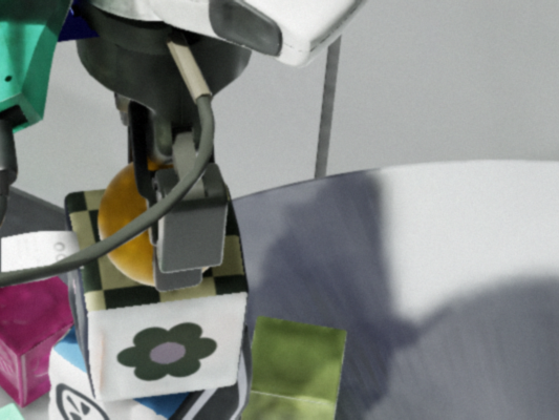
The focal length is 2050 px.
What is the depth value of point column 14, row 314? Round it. Close to 4 ft.
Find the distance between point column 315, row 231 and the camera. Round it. That's 4 ft.
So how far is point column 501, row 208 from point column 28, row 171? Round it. Just about 3 ft.
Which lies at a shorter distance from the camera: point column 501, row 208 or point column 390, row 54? Point column 501, row 208 is closer.
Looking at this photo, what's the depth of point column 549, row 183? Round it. It's about 4 ft away.
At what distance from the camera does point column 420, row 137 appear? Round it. Estimated at 6 ft.
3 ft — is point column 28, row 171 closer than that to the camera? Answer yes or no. no
